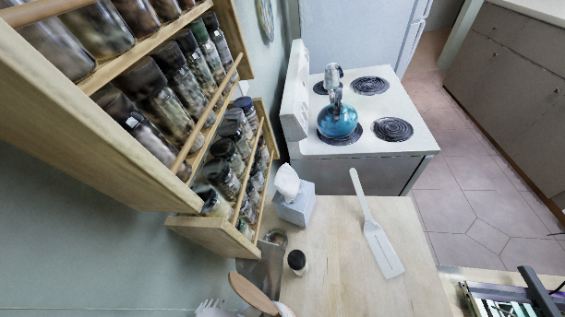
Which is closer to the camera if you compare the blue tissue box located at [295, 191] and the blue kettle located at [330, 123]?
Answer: the blue tissue box
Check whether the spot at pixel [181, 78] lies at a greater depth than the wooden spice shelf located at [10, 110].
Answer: yes
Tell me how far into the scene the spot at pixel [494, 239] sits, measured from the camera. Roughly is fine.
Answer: approximately 129 cm
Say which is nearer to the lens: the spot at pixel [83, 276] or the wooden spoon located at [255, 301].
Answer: the spot at pixel [83, 276]
